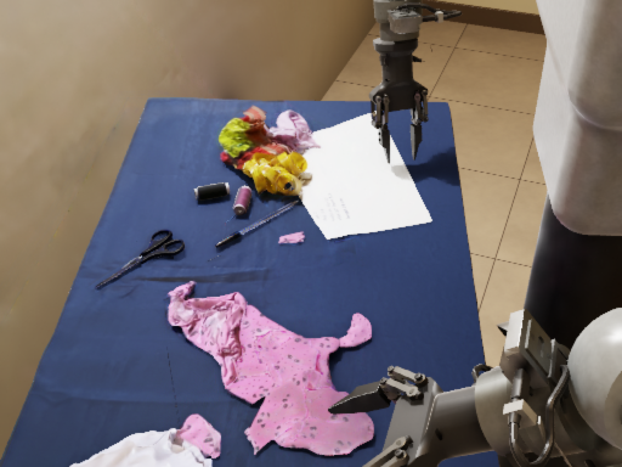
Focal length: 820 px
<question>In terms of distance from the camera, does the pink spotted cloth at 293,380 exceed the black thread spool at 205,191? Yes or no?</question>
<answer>No</answer>
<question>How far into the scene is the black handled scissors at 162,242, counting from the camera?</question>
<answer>4.0 feet</answer>
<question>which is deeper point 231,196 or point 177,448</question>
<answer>Point 231,196</answer>
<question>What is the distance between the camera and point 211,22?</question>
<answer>6.9 feet</answer>
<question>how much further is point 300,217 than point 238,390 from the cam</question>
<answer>0.9 feet</answer>
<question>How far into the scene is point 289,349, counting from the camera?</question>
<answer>3.5 feet</answer>
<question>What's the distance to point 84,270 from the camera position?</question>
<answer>3.9 feet</answer>
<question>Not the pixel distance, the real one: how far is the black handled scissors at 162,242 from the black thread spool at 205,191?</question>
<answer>0.4 feet</answer>
